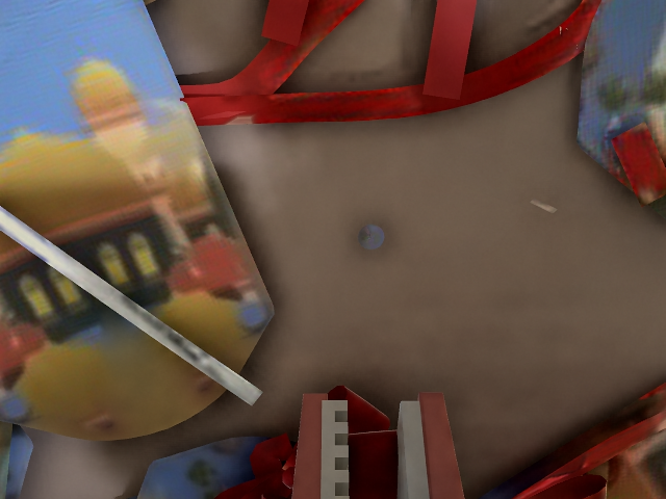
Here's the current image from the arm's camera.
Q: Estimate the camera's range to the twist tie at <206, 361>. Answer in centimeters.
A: Around 13.7 centimeters.
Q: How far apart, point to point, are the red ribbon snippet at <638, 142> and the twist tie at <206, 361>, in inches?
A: Around 3.5 inches.
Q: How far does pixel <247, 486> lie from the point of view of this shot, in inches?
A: Around 5.7 inches.
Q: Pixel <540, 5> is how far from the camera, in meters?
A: Around 0.124 meters.
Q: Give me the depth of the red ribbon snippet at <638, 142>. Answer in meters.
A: Around 0.127 meters.
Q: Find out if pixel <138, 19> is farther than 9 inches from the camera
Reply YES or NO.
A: NO.
